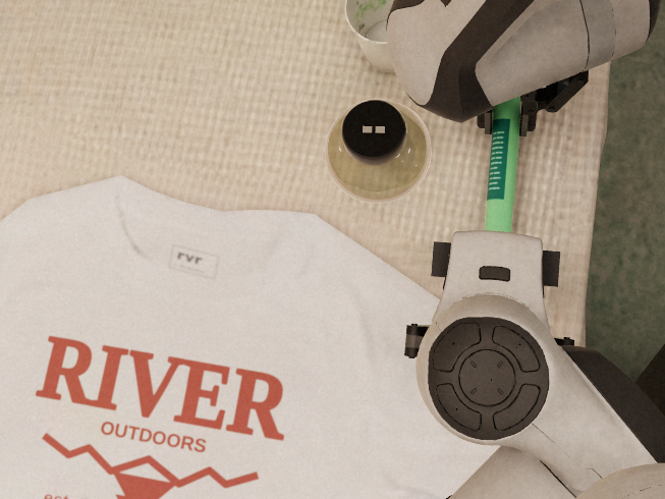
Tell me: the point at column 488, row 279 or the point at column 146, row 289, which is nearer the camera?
point at column 488, row 279
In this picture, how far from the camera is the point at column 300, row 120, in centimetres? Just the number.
110.1
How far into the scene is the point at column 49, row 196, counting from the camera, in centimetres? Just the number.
110.3
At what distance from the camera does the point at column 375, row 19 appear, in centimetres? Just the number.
110.4
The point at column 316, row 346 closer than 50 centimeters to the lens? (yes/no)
No.
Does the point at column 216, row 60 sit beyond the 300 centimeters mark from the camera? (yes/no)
No.
